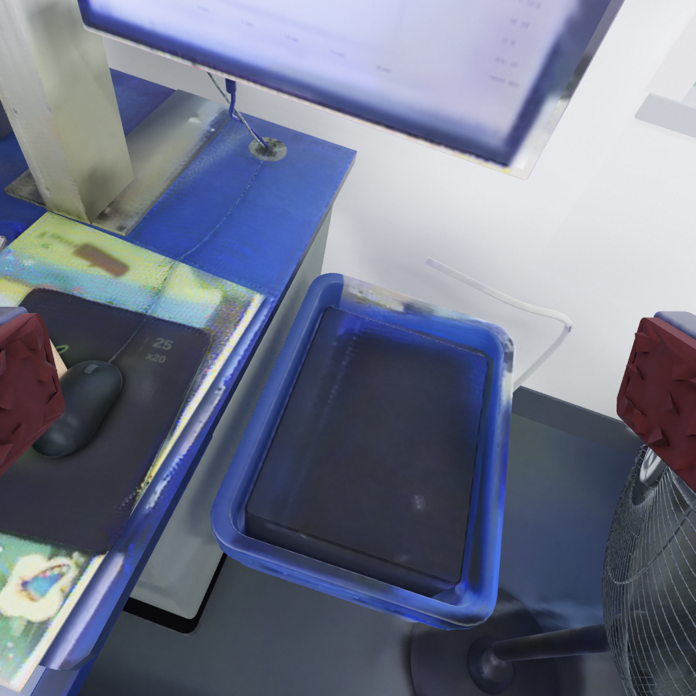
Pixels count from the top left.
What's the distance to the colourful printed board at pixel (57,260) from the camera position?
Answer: Depth: 0.563 m.
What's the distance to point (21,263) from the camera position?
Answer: Depth: 0.552 m.
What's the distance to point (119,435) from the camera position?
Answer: Depth: 0.459 m.
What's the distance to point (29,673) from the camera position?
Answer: Depth: 0.354 m.
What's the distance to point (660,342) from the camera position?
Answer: Depth: 0.068 m.
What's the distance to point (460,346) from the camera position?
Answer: Depth: 0.813 m.
